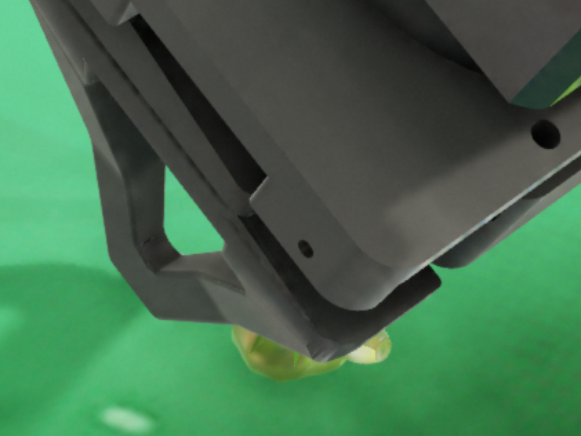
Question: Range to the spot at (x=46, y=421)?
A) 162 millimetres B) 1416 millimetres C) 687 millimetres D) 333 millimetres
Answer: D

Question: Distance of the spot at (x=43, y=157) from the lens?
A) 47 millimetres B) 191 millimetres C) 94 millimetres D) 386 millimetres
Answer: D

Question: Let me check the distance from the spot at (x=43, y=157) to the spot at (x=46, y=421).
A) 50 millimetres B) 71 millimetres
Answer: B

